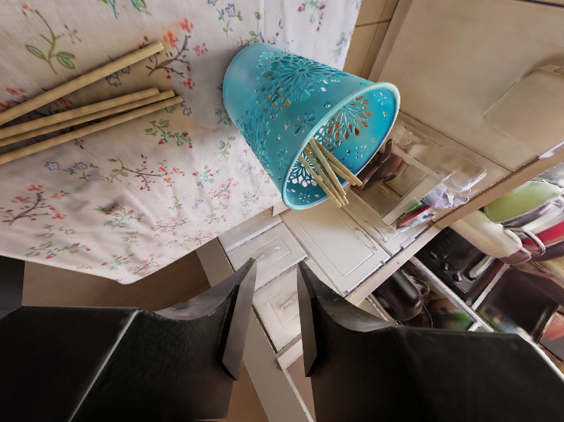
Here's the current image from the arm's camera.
What's the distance between the spot at (290, 155) and the teal perforated utensil cup at pixel (277, 163)? In centimetres, please. -> I get 1.8 cm.
From where this photo was taken, how far away is the chopstick at pixel (96, 108)? In centimetres, please. -> Looks like 15.1 cm.
30 cm — is the teal perforated utensil cup at pixel (277, 163) closer than that to the camera? -> Yes
Give me the depth of the spot at (261, 168). In centimetres, please. -> Its depth is about 34.8 cm.
what is distance of the spot at (93, 98) to the camera
In centimetres, please. -> It's 15.2 cm away.
